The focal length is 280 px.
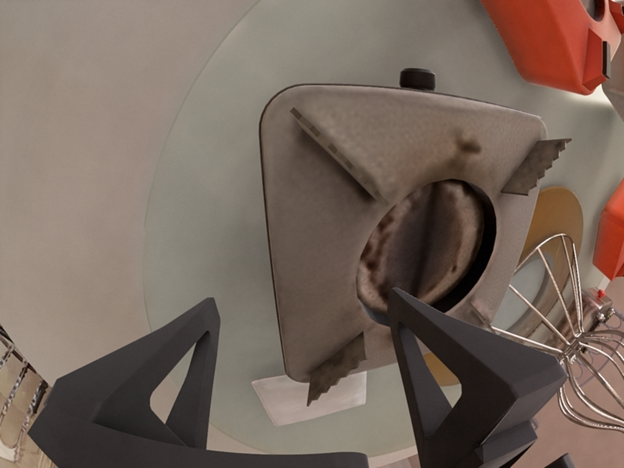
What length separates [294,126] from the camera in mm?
96

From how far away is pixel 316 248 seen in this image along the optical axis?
12.1 cm

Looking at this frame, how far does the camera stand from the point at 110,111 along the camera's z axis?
145 millimetres

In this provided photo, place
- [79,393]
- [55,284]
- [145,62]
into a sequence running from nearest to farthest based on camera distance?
[79,393] < [145,62] < [55,284]

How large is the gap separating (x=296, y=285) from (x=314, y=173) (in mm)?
53

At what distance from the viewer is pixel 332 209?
0.375 feet

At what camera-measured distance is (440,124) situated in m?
0.107

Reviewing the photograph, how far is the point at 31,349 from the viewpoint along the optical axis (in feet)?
0.687

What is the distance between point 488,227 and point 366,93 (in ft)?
0.380

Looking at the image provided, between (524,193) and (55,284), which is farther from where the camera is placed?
(55,284)

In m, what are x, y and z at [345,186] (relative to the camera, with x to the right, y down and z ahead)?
(0.013, -0.019, 0.111)

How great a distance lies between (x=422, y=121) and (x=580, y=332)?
1.283 ft

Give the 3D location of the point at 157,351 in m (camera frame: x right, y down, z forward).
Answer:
(-0.042, 0.032, 0.063)

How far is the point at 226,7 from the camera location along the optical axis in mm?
134

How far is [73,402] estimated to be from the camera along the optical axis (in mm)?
35

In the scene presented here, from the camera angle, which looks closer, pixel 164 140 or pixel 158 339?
pixel 158 339

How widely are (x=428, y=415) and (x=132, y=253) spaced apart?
22.6 cm
